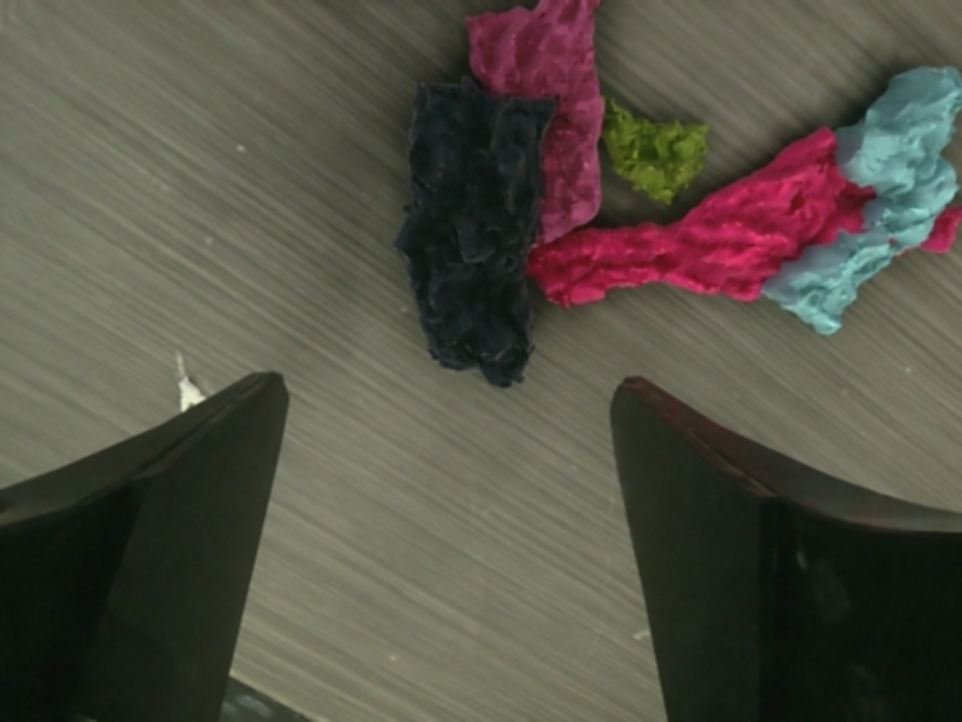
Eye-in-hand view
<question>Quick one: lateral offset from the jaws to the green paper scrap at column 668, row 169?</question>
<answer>6.1 cm right</answer>
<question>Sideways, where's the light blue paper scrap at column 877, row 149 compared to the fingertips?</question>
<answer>11.4 cm right</answer>
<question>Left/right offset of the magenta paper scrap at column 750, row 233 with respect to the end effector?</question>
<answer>8.5 cm right</answer>
